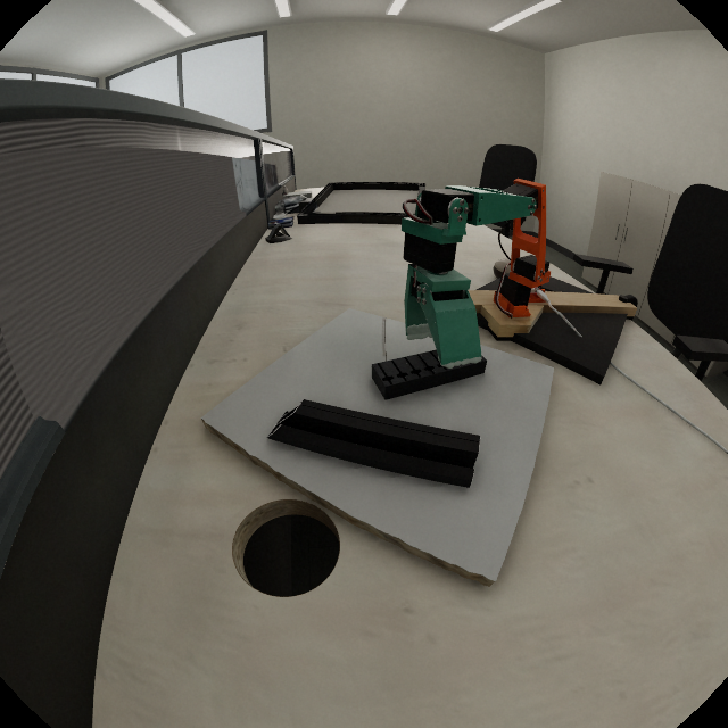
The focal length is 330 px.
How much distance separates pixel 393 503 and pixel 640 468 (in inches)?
9.96

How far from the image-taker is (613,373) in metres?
0.355

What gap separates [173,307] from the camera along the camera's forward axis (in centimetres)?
36.0

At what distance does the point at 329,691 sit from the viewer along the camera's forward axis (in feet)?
0.411

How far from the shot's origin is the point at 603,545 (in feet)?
0.603

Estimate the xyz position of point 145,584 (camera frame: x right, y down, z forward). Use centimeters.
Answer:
(-16.3, 16.4, 16.9)

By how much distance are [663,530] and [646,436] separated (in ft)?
0.396

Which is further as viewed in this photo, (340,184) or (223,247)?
(340,184)

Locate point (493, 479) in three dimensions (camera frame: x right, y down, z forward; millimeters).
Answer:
(100, 90, 233)

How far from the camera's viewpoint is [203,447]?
0.284 meters

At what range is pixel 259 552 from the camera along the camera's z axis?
0.577m

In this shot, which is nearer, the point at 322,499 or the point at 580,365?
the point at 322,499

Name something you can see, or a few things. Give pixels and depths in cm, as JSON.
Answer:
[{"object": "black profile", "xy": [373, 449], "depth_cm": 24.5}]

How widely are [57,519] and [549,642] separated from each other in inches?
13.01

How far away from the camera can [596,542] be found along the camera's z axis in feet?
0.616

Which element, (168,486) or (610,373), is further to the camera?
(610,373)

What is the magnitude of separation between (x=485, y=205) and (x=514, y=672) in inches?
13.84

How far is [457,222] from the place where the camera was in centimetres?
24.4
